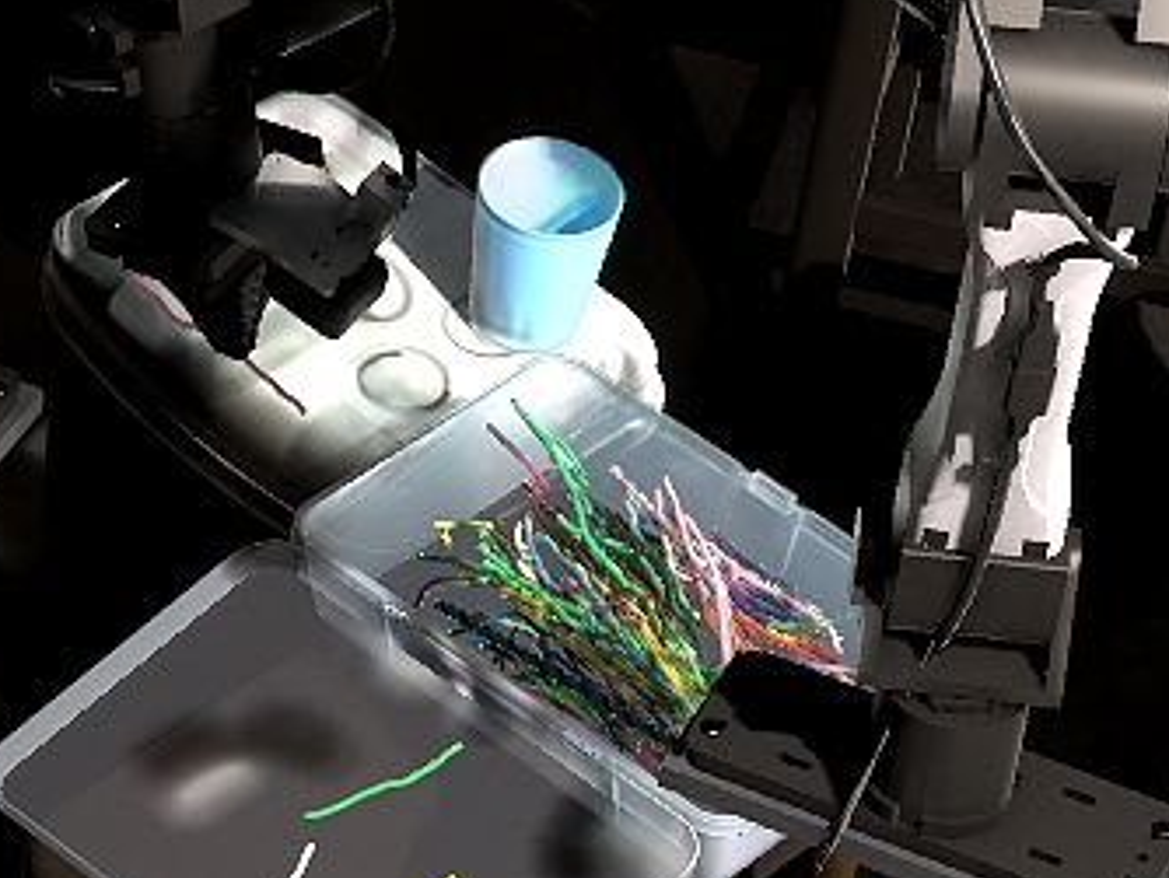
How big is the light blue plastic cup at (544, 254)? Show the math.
True size ≈ 10.6 cm
Edge pixels: (538, 353), (552, 140)
Size in the image = √((552 - 538)² + (353 - 140)²) = 213 px
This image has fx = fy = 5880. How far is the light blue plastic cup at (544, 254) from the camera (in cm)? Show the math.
Distance from the camera = focal length · true size / size in the image = 5880 · 10.6 / 213 = 292.6 cm
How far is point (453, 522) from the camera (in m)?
2.761
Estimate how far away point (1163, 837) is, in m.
2.387
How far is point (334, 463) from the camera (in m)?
2.858
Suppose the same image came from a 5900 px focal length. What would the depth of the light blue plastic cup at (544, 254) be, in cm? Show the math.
Distance from the camera = focal length · true size / size in the image = 5900 · 10.6 / 213 = 293.6 cm
